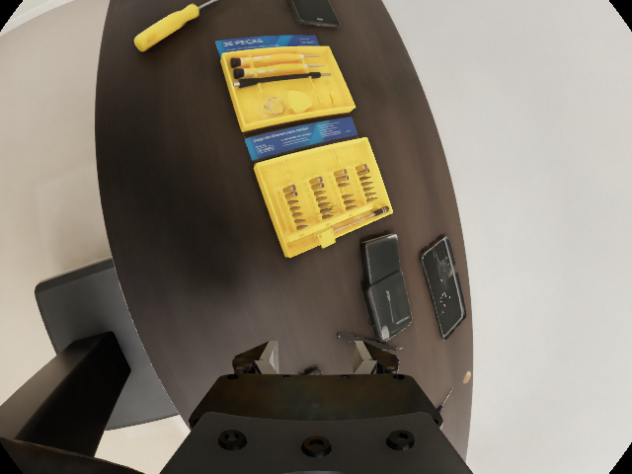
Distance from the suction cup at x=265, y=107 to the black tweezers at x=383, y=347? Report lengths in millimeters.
330 millimeters
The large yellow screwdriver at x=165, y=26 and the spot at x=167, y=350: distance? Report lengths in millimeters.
360 millimeters
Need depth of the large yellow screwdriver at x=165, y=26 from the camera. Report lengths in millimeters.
193 millimeters
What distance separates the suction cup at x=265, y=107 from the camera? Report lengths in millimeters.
256 millimeters
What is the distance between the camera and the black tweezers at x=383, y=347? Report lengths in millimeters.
318 millimeters
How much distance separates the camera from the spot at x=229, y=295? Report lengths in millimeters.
247 millimeters
